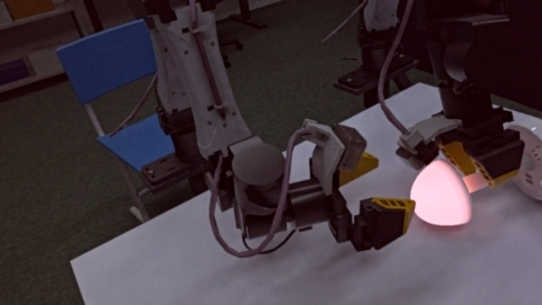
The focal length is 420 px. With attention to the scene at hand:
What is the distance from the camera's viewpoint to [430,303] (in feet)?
1.603

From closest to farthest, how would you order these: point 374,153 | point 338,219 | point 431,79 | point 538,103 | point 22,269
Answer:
1. point 338,219
2. point 374,153
3. point 22,269
4. point 538,103
5. point 431,79

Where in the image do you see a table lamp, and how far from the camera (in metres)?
(442, 180), 0.543 metres

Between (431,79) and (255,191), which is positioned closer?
(255,191)

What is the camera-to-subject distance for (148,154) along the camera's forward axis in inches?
54.06

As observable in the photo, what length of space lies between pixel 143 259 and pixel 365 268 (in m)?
0.323

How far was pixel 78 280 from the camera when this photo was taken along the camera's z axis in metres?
0.613

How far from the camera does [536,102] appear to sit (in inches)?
75.17

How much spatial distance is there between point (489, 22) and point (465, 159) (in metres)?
0.228

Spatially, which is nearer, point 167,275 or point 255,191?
point 255,191

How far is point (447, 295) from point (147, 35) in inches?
55.05

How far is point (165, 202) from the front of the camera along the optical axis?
1.795 m

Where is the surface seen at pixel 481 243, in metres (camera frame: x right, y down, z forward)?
(0.275, 0.119, 0.550)

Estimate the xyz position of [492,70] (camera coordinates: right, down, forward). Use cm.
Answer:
(22.7, -8.4, 43.1)

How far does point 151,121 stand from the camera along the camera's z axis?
5.249ft

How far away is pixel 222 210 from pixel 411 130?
255mm

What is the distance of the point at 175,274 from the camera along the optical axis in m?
0.592

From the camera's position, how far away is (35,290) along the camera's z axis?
148.0 cm
